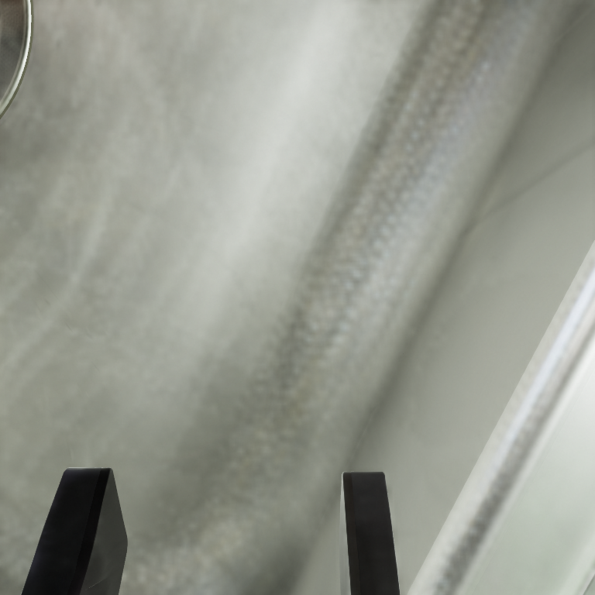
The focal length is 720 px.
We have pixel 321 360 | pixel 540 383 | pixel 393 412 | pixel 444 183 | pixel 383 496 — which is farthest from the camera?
pixel 321 360

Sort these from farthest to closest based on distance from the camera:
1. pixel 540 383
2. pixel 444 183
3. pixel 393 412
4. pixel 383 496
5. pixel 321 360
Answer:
pixel 321 360, pixel 444 183, pixel 393 412, pixel 540 383, pixel 383 496

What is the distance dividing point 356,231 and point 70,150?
11.5cm

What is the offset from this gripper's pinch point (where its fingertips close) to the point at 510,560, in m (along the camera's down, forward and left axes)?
(0.016, 0.018, -0.053)

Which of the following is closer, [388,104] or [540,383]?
[540,383]

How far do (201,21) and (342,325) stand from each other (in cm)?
12.5

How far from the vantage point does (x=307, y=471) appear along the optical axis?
274mm

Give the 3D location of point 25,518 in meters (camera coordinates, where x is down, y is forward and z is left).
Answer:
(0.092, 0.298, 0.113)

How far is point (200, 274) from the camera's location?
0.282m

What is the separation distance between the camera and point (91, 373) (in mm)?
290

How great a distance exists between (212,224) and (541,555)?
0.179m

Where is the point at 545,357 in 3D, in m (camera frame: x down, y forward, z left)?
(0.011, 0.136, -0.047)

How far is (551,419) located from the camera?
0.134 metres

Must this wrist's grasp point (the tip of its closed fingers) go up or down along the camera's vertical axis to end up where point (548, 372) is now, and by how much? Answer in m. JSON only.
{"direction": "up", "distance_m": 0.020}

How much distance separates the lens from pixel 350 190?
0.273 metres

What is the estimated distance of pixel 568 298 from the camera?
136mm

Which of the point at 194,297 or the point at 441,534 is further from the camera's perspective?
the point at 194,297

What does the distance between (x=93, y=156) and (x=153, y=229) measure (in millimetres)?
36

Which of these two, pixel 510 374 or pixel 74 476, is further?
pixel 510 374

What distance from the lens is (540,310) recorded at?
5.76 inches

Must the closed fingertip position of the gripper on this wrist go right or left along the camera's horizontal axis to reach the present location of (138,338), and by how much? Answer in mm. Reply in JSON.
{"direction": "left", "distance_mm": 52}

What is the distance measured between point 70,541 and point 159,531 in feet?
0.684

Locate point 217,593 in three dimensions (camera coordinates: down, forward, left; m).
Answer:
(0.117, 0.285, 0.032)

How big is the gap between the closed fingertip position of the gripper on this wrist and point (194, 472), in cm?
18.0

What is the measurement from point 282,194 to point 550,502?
0.168 metres

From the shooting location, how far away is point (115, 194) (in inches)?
10.95

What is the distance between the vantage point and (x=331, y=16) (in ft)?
0.866
